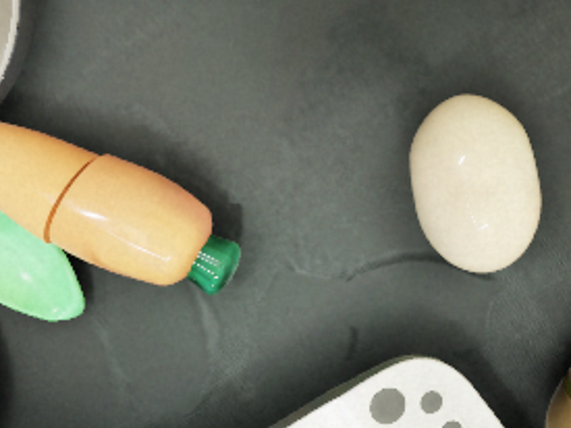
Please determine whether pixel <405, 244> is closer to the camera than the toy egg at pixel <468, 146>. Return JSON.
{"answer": false}
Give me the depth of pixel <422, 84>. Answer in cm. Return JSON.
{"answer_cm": 24.3}
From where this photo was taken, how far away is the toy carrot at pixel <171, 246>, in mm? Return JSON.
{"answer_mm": 234}
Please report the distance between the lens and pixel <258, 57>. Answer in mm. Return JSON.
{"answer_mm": 249}
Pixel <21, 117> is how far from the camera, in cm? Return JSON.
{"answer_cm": 26.6}
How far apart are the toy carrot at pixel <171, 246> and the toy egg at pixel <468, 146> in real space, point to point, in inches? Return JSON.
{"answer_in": 4.0}
